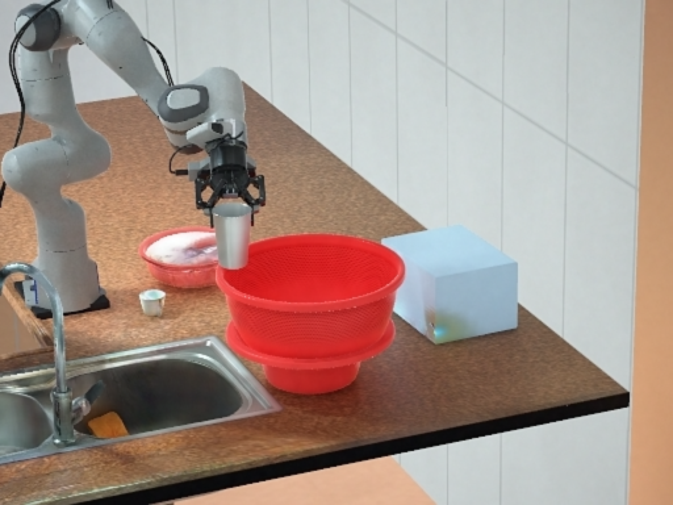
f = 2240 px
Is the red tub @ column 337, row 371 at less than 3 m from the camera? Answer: No
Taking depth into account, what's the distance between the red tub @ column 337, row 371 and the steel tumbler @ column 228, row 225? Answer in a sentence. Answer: The direct distance between the red tub @ column 337, row 371 and the steel tumbler @ column 228, row 225 works out to 0.39 m.
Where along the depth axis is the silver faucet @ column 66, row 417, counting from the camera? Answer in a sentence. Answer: As far as I can tell, the silver faucet @ column 66, row 417 is 4.43 m from the camera.
